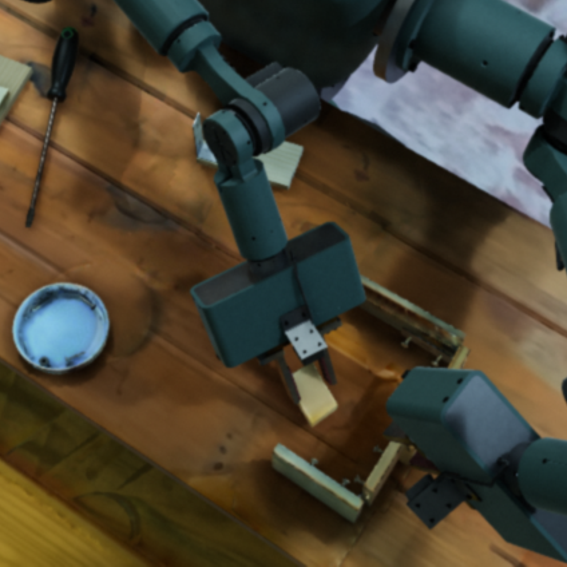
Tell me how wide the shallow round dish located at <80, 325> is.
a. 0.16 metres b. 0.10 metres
b.
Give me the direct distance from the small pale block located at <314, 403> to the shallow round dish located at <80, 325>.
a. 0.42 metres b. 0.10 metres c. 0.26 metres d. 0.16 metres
c.
